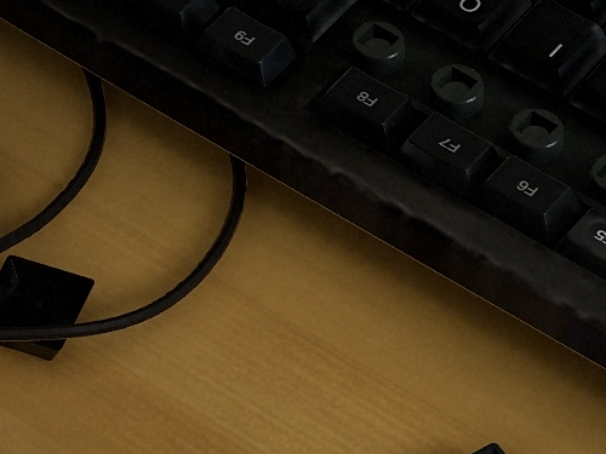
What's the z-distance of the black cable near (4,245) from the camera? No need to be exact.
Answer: 0.72 m
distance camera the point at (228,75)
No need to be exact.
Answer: 0.73 m
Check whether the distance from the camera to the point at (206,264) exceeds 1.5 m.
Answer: No
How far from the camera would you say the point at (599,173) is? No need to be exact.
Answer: 0.72 m
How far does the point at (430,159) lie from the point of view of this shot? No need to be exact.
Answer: 0.71 m
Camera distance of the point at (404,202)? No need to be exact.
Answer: 0.71 m
